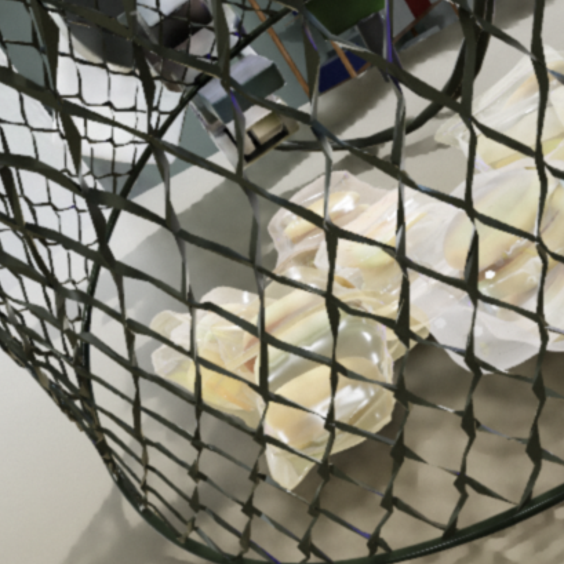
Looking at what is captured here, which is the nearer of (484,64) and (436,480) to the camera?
(436,480)

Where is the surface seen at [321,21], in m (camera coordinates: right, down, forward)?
(0.019, -0.126, 0.361)

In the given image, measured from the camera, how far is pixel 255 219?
0.276ft

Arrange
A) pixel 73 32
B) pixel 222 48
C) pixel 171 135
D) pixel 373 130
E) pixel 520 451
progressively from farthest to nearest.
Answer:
pixel 373 130, pixel 171 135, pixel 73 32, pixel 520 451, pixel 222 48

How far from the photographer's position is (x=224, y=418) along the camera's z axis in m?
0.108

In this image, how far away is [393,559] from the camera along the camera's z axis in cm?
12.1

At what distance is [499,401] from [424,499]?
0.025m

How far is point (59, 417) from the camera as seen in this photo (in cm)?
30.3

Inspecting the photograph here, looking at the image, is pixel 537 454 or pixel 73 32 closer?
pixel 537 454

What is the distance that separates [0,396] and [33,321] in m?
0.165

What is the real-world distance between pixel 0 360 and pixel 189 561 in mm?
389

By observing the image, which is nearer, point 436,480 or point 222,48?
point 222,48

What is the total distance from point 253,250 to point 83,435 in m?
0.201

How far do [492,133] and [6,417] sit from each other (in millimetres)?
325

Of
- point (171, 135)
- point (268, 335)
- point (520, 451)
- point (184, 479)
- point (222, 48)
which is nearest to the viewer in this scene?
point (222, 48)

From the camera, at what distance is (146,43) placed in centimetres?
7.0

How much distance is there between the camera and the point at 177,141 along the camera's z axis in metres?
0.382

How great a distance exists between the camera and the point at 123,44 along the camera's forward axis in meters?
0.306

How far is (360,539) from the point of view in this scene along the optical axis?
0.131 meters

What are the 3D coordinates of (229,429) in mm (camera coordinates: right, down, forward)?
(-14, 40, 199)

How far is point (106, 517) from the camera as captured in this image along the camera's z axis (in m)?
0.196

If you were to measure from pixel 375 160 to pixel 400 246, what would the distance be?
0.038ft

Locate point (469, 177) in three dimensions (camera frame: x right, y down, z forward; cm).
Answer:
(2.2, -1.2, 8.7)
